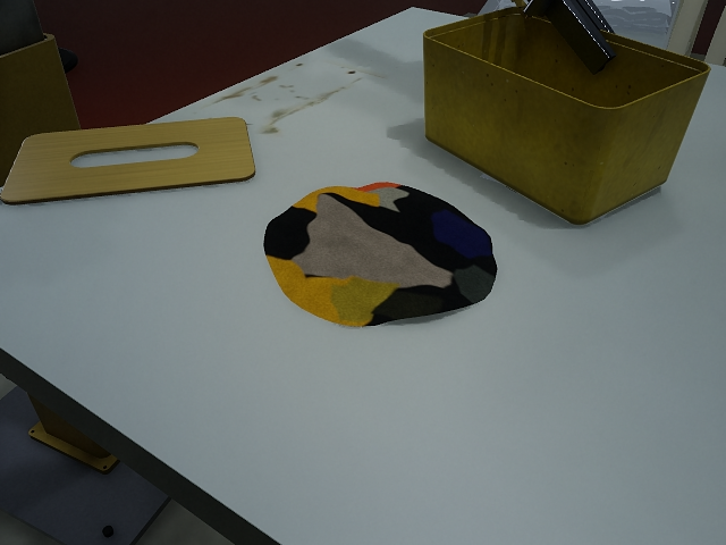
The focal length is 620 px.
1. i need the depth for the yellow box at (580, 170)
17.8 inches
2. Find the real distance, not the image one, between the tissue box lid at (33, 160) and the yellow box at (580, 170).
18.2 inches
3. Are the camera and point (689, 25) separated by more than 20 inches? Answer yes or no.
yes
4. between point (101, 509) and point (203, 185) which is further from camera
point (101, 509)
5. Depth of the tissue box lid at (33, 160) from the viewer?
21.6 inches
